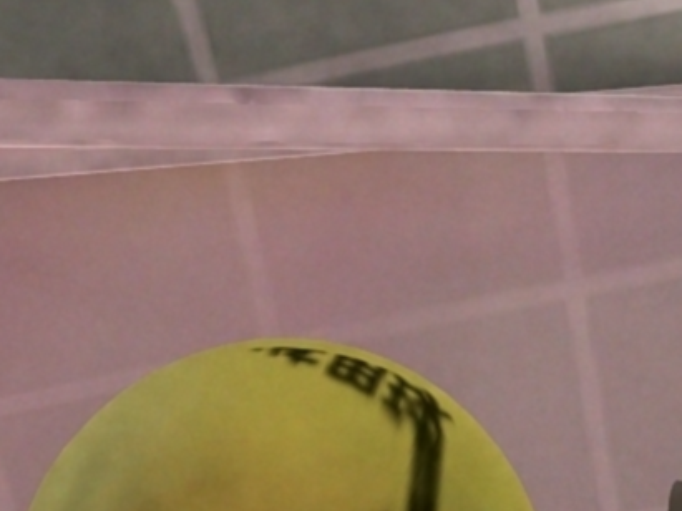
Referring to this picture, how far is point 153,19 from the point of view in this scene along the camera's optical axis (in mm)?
175

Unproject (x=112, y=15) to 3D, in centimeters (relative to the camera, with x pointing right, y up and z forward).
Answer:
(-3.2, 3.4, 17.5)

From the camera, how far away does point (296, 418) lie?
13.2 centimetres

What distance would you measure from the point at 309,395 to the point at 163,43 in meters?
0.065

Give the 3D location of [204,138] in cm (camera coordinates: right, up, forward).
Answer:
(-1.2, 1.0, 11.0)

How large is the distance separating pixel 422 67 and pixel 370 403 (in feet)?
0.194

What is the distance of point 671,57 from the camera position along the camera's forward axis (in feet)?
0.574

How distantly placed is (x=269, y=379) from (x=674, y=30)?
0.081m

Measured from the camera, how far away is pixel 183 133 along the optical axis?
0.109 meters

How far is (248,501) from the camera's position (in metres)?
0.125

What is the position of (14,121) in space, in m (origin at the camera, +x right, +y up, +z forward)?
(-0.027, 0.011, 0.104)

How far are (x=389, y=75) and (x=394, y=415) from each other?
5.9 cm

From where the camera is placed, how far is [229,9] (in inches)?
6.88

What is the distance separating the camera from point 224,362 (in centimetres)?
14.3

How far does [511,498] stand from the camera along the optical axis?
0.462ft

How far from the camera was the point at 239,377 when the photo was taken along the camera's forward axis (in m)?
0.138
